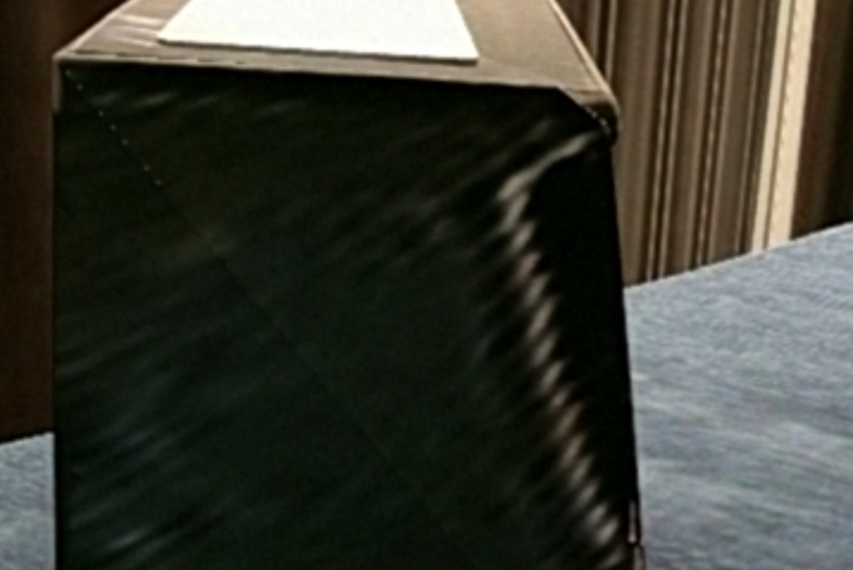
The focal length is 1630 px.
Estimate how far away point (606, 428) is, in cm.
22.3
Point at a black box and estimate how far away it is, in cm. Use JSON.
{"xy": [356, 187], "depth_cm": 20.7}
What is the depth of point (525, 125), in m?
0.208
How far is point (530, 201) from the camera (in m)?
0.211
